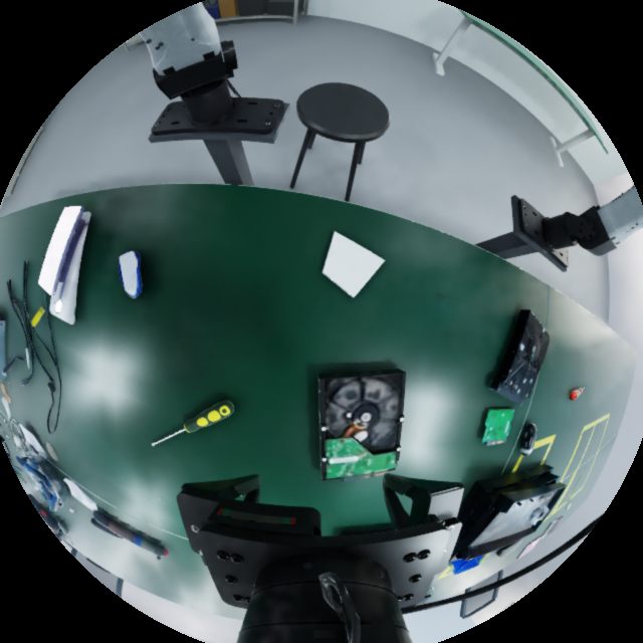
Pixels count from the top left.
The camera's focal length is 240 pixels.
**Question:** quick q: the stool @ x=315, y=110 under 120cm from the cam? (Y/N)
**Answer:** Y

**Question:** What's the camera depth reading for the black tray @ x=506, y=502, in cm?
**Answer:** 22.4

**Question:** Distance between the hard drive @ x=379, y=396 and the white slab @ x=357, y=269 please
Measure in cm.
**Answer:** 14.8

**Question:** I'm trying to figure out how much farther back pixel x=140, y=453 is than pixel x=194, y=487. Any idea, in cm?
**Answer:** 15.9

